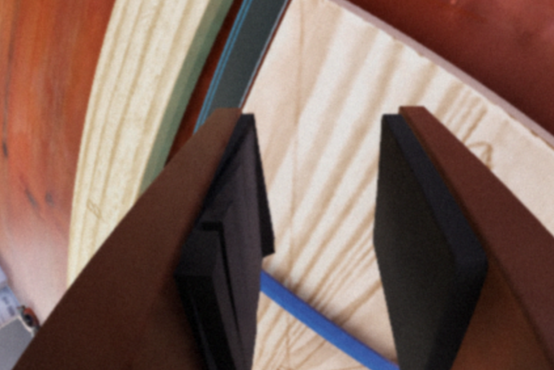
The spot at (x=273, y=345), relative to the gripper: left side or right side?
left
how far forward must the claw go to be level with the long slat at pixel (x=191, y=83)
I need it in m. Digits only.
0.09
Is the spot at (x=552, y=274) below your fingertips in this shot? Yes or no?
yes
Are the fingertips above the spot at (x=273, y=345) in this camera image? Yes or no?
yes
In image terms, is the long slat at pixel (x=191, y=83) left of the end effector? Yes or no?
yes
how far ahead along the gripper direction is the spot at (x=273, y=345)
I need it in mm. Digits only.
51
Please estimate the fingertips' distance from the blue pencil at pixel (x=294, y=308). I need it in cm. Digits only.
9
